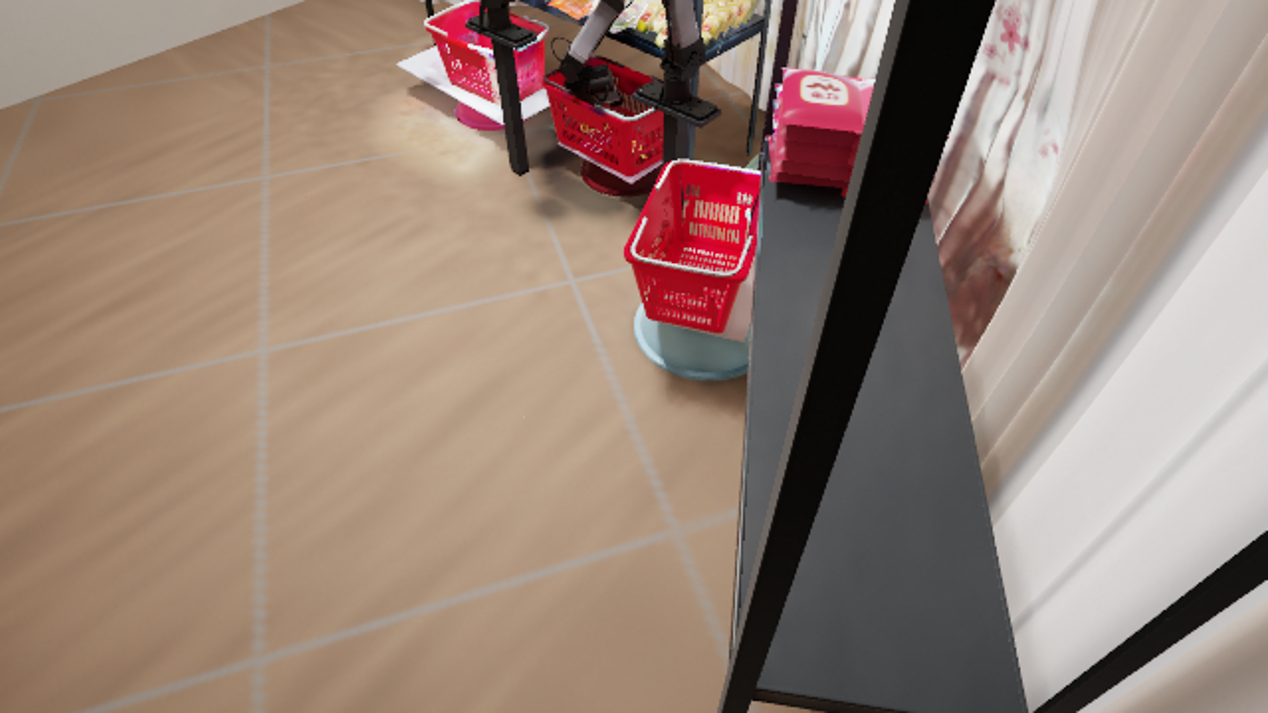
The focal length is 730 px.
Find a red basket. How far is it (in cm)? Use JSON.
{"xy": [674, 278], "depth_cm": 151.3}
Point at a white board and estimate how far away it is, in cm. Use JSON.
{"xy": [430, 60], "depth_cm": 258.2}
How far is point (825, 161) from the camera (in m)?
1.42
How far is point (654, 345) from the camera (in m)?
1.77
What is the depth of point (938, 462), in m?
1.05
